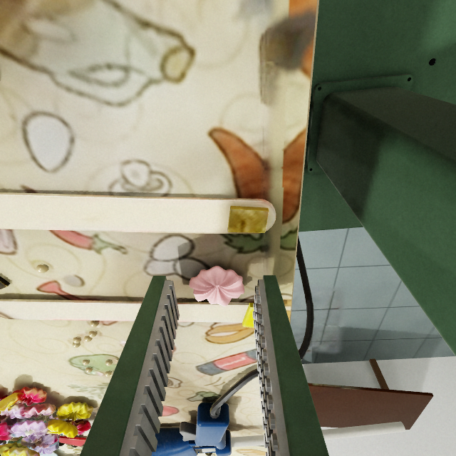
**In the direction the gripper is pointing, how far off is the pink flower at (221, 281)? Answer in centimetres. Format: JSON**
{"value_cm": 0.8}

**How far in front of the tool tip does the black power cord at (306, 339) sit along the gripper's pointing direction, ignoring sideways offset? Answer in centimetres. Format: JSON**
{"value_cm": 2.2}

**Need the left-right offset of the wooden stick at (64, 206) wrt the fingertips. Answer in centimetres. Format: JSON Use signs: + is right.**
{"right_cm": -5.2}

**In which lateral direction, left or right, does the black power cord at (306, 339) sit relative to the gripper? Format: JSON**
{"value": "right"}

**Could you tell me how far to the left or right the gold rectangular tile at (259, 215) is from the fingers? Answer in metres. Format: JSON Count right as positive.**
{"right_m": 0.016}

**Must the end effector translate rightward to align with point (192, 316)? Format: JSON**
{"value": false}

